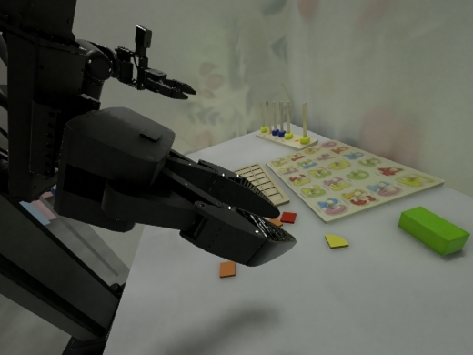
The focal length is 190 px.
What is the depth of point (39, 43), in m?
0.085
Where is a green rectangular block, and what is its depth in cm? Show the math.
Location: (417, 221)
Endpoints: (424, 244), (439, 216)
Apparent size = √((439 − 424)² + (244 − 216)²) = 32 px
Actual size ≈ 4.3 cm
Distance from the camera = focal length × actual size ÷ apparent size = 190 × 4.3 ÷ 32 = 25.5 cm
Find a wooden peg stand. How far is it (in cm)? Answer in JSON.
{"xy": [266, 136], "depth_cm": 77.4}
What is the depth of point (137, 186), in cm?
10.5
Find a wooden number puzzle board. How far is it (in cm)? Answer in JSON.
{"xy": [335, 173], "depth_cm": 42.8}
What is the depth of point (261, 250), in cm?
12.7
